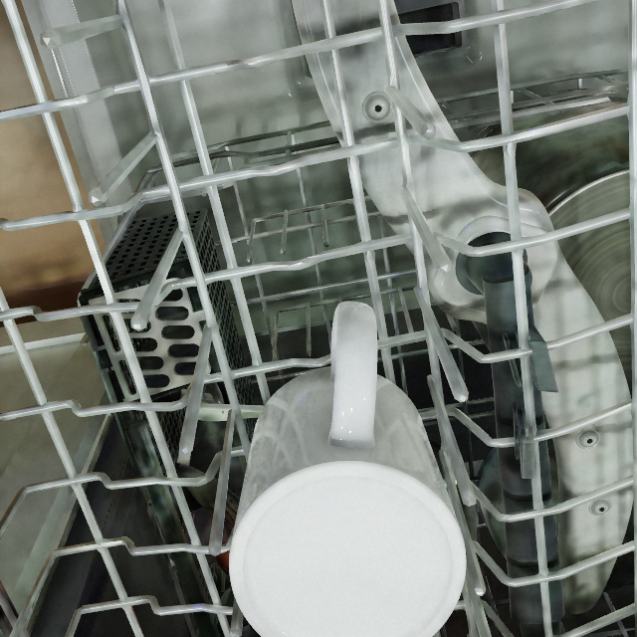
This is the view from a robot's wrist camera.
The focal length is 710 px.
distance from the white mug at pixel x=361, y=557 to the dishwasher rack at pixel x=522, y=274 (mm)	122
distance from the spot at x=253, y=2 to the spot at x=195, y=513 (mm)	471
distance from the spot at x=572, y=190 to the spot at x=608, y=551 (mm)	248
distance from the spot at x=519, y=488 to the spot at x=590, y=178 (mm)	248
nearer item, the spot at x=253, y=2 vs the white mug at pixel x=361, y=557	white mug at pixel x=361, y=557
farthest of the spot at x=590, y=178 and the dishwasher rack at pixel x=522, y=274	spot at x=590, y=178
